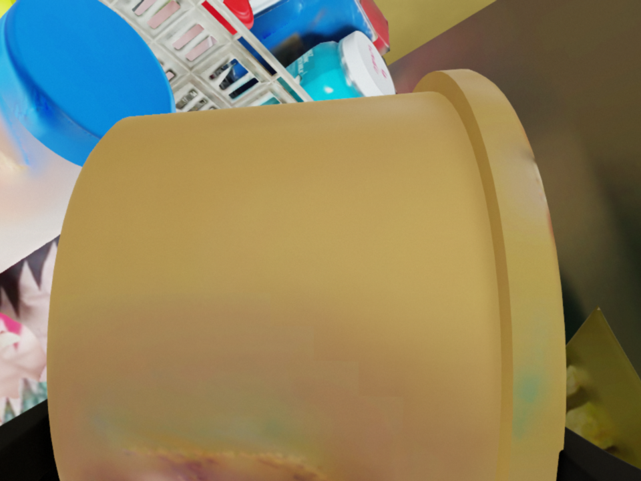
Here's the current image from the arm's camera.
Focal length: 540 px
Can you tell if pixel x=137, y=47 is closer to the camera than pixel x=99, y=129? no
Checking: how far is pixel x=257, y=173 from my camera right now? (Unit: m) 0.096
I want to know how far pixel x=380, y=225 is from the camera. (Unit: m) 0.089
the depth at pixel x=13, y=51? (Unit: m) 0.192
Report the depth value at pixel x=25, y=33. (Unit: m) 0.196
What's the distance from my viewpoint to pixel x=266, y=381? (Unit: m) 0.085
